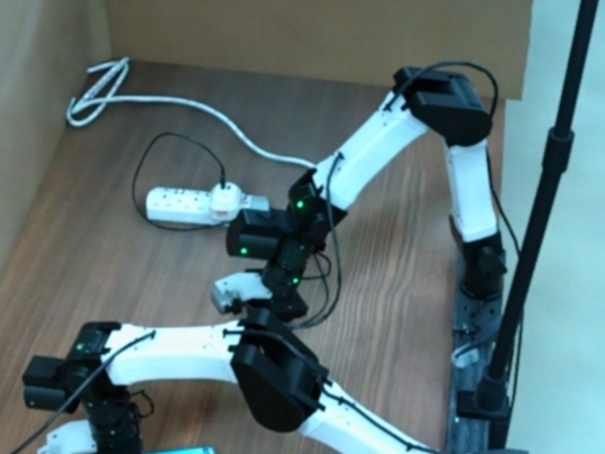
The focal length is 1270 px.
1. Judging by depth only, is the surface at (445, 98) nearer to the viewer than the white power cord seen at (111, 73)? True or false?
true
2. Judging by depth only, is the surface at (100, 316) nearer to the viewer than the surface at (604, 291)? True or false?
true
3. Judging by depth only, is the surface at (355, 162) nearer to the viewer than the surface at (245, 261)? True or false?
true
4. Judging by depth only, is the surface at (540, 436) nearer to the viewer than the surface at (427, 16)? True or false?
false
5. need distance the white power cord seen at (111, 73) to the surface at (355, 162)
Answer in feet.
2.8 ft
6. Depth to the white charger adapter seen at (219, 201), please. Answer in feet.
7.0 ft
